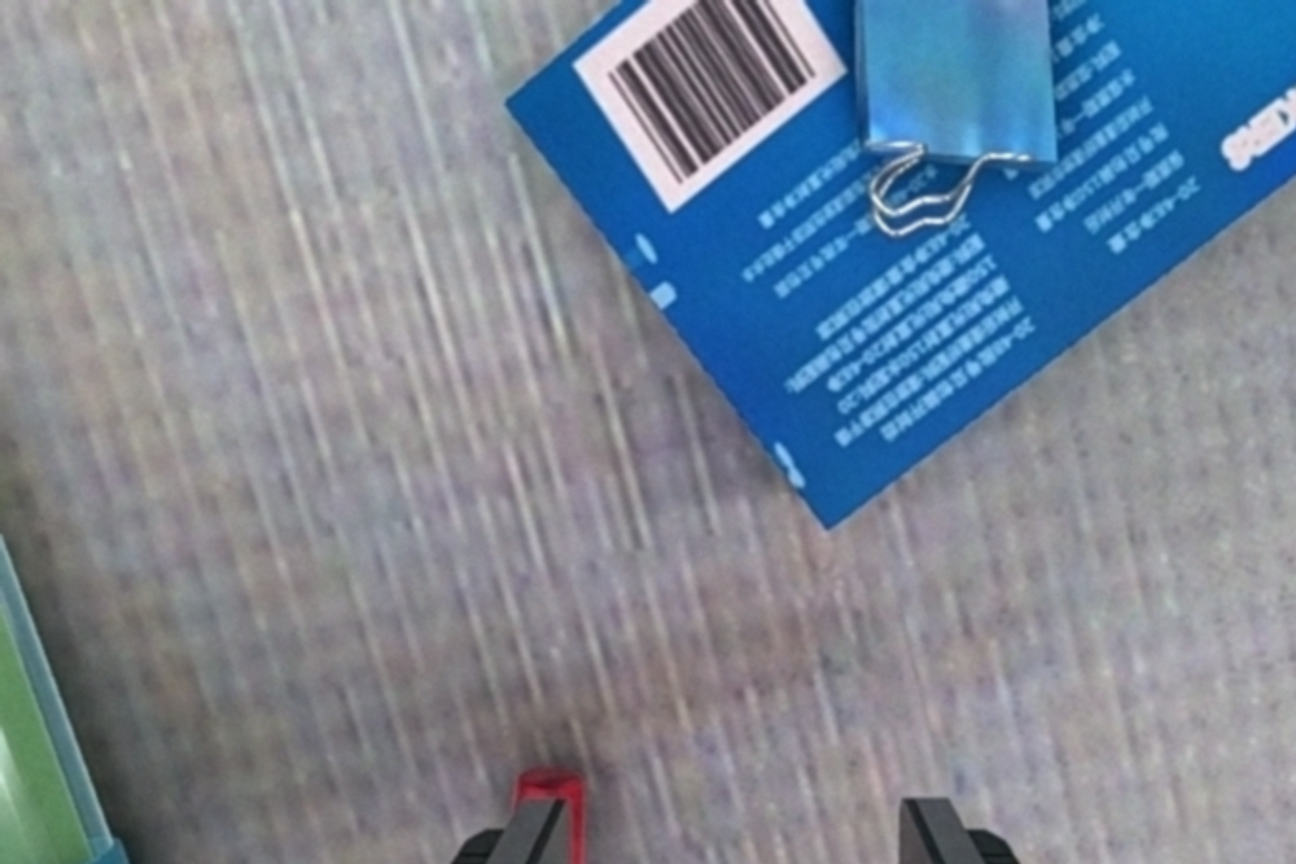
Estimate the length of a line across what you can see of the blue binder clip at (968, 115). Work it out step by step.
True size ≈ 3.3 cm
Edges: (857, 119), (1054, 113)
Size in pixels = √((1054 - 857)² + (119 - 113)²) = 197 px
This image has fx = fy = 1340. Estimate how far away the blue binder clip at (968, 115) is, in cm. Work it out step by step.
Depth = focal length × true size / size in pixels = 1340 × 3.3 / 197 = 22.4 cm
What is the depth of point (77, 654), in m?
0.306
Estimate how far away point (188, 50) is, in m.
0.285
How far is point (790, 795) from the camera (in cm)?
31.2
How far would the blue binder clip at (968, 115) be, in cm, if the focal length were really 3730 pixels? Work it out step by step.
Depth = focal length × true size / size in pixels = 3730 × 3.3 / 197 = 62.5 cm
